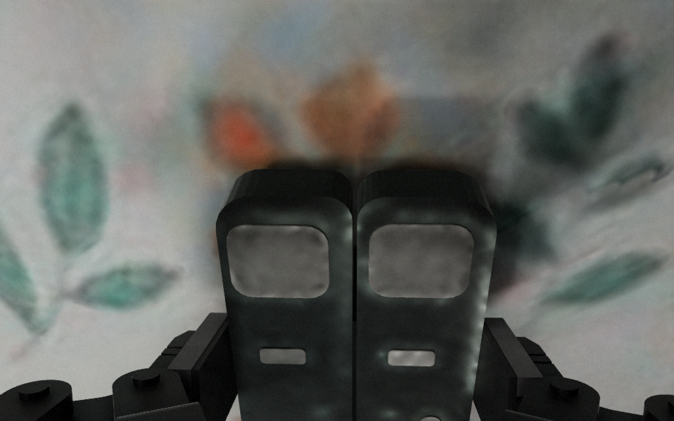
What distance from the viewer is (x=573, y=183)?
0.467 ft

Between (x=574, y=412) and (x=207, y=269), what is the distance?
9.9 centimetres

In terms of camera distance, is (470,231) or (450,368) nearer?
(470,231)

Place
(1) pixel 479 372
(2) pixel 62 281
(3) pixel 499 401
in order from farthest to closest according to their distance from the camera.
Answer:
(2) pixel 62 281
(1) pixel 479 372
(3) pixel 499 401

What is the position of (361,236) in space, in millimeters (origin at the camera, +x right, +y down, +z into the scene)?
(5, 6, 126)

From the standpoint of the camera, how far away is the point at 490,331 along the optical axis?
0.446 feet

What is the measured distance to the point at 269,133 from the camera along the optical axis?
5.45 inches

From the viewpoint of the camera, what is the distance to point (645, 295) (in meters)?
0.158

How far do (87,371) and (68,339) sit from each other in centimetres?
1.3

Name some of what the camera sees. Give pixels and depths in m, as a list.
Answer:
- black folded stand (270, 285): 0.133 m

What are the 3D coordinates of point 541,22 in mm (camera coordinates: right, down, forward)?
(44, -40, 124)

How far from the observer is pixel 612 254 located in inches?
5.99

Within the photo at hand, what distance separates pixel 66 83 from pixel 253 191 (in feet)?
0.171

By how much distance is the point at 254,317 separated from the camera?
0.455ft

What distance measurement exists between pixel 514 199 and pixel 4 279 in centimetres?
14.0

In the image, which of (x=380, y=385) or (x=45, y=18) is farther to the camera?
(x=380, y=385)

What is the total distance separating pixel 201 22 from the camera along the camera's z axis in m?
0.126

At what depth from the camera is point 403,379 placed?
0.481ft
